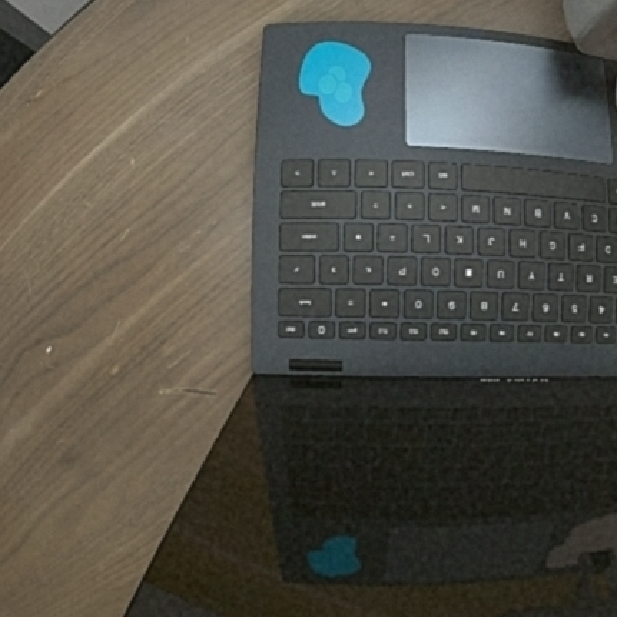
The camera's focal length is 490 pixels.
The real-world distance between pixel (591,544) and the laptop at (415,258) is approximately 177 mm.
The real-world distance between pixel (395,518) and pixel (513,604) is approximately 50 mm.
The real-world distance between pixel (192,332) and pixel (334,526) is approximately 173 mm.
